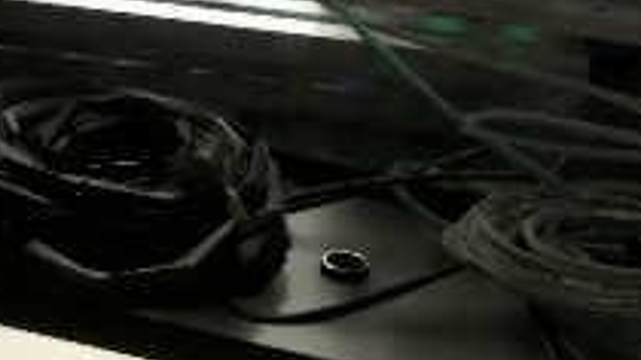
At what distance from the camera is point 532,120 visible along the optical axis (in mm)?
2285

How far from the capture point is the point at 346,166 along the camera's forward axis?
2.283 m

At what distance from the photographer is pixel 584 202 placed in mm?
2233

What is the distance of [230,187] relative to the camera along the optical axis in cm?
218.4

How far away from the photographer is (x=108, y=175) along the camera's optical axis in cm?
217.6

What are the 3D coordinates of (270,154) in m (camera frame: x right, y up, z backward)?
(-0.022, 0.011, -2.288)

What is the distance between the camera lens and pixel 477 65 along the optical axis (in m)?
2.312

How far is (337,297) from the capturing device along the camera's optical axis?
2.194m

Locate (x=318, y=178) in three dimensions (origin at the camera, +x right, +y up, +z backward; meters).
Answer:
(-0.001, 0.001, -2.286)

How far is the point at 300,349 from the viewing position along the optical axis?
2.146 metres

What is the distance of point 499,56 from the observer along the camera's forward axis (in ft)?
7.587
